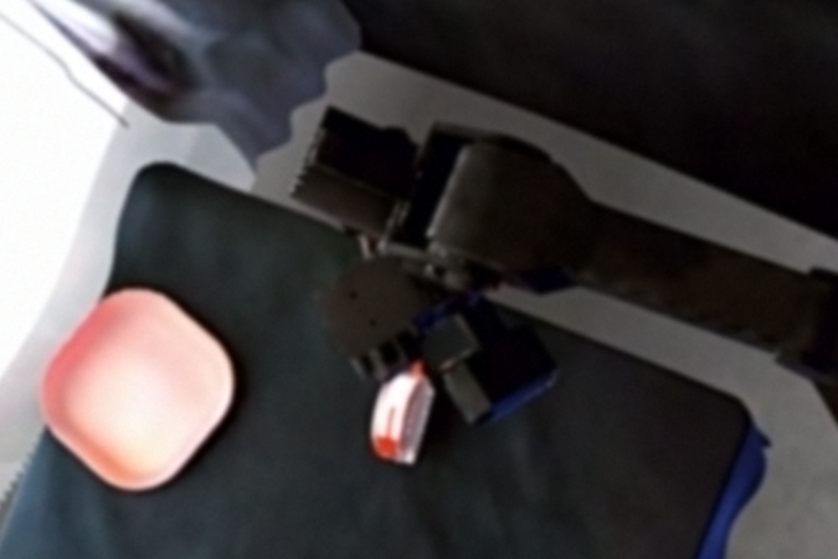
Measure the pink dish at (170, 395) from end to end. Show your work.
Physical size ≈ 13.3 cm
Opposite edges: (80, 456), (192, 321)
Size in pixels = √((192 − 80)² + (456 − 321)²) = 175 px
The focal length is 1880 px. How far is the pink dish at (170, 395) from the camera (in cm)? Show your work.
Distance from the camera = focal length × physical size ÷ size in pixels = 1880 × 13.3 ÷ 175 = 142.9 cm
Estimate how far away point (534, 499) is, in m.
1.38
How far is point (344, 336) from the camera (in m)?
1.10
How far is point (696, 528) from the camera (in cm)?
135.4
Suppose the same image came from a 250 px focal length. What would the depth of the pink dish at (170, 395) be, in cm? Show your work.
Distance from the camera = focal length × physical size ÷ size in pixels = 250 × 13.3 ÷ 175 = 19.0 cm
